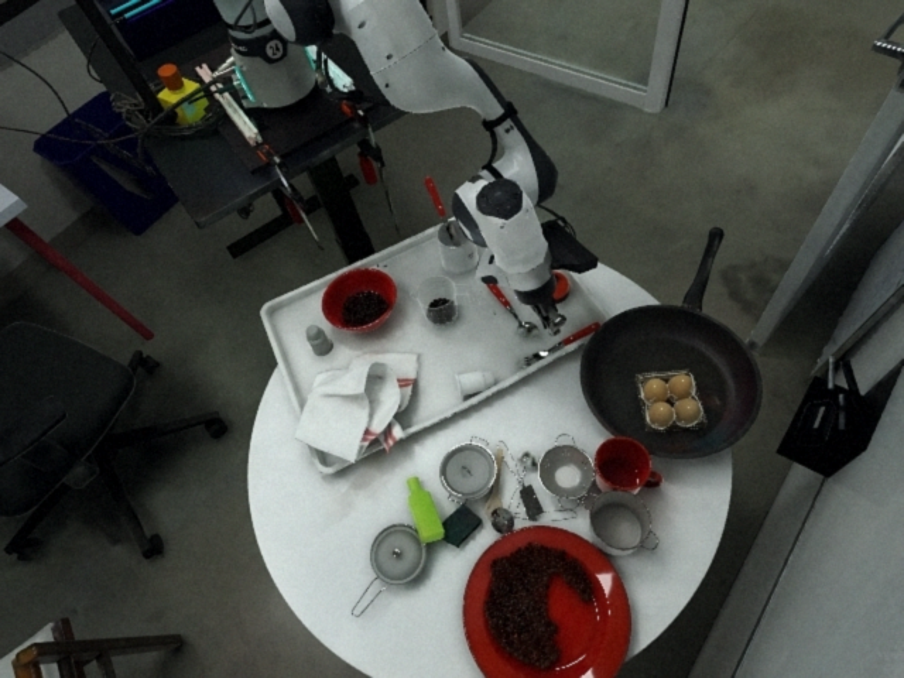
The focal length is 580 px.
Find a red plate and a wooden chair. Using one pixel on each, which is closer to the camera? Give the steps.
Red plate: at (589, 649), depth: about 87.9 cm
Wooden chair: at (58, 660), depth: about 116.8 cm
Comparison: 87.9 < 116.8
Closer to the camera: red plate
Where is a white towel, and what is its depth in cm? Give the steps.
Position in the image: (352, 394)
Opposite edges: (309, 393), (402, 411)
Apparent size = sqrt((402 - 309)^2 + (411 - 393)^2) = 95 px
True size: about 18.8 cm
Distance = focal length * true size / apparent size = 580 * 18.8 / 95 = 114.8 cm
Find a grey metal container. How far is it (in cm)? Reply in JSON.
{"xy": [610, 513], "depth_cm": 98.0}
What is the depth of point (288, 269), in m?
2.348
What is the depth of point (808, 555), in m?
0.957
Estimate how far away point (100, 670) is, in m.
1.279
